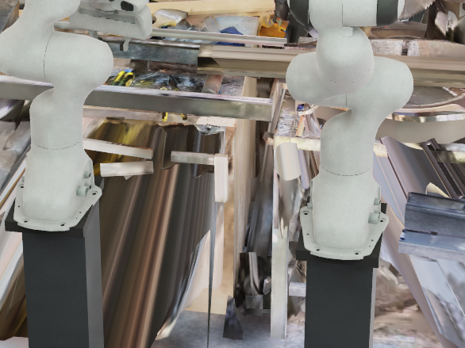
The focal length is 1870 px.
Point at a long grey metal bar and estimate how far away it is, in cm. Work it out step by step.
Location: (161, 100)
Edges: (100, 106), (276, 100)
Apparent size = √((276 − 100)² + (106 − 100)²) = 176 px
Real size ≈ 40.9 cm
Depth = focal length × real size ÷ apparent size = 1870 × 40.9 ÷ 176 = 434.6 cm
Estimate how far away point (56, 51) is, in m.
3.838
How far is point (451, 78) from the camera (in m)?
4.289
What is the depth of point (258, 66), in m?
4.339
